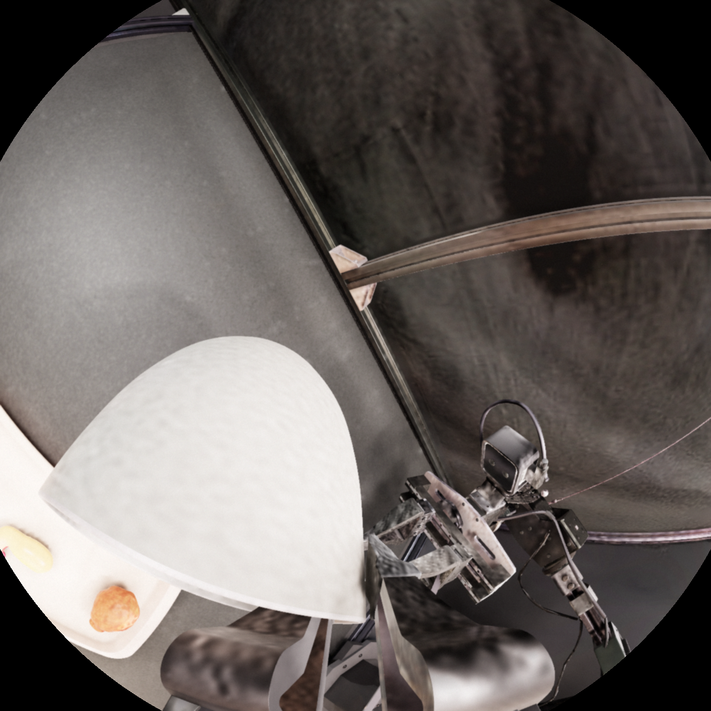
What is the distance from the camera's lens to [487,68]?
0.346ft

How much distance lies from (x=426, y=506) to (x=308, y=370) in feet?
0.661

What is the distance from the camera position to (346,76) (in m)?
0.156

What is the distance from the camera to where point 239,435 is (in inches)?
2.47

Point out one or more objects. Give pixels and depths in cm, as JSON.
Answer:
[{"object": "deep round container", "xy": [266, 452], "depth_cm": 6.4}]

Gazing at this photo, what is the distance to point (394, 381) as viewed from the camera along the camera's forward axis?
1.149 ft

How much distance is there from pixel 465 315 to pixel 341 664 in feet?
1.662

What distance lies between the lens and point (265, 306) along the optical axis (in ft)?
0.788

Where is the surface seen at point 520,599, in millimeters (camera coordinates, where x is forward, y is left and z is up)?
(331, -326, -481)

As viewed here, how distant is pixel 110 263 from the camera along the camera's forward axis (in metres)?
0.139

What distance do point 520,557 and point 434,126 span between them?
28.24 inches

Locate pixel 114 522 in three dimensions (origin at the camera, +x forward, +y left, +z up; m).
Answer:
(0.031, 0.045, -0.031)

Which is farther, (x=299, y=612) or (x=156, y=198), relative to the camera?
(x=156, y=198)

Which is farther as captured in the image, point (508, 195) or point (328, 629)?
point (508, 195)

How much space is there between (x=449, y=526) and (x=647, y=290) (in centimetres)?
27.1

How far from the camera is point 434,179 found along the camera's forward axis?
19.2 centimetres

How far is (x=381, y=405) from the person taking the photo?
13.76 inches

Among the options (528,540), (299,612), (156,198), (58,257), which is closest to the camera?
(299,612)
